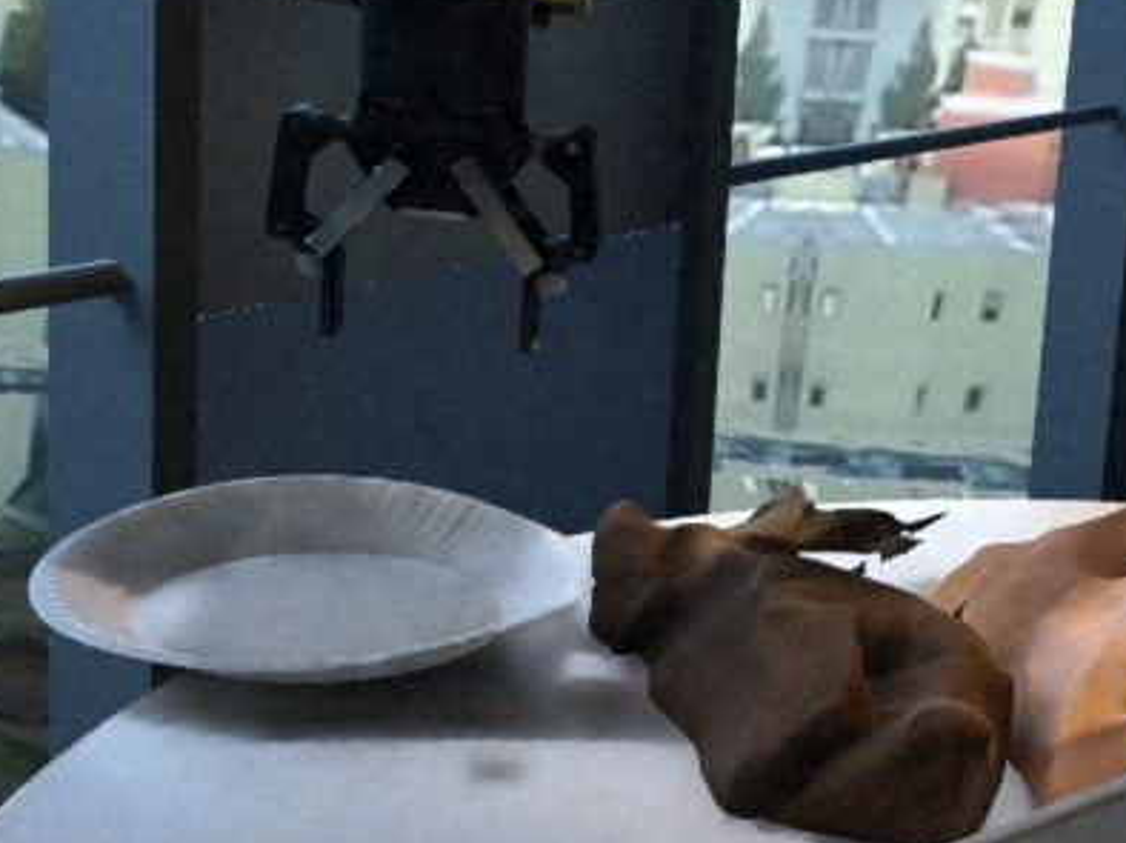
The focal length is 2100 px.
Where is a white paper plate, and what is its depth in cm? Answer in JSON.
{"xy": [255, 598], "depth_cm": 87.4}
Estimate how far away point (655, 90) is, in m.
2.839
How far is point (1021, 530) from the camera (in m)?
1.032
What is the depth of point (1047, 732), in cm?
73.2
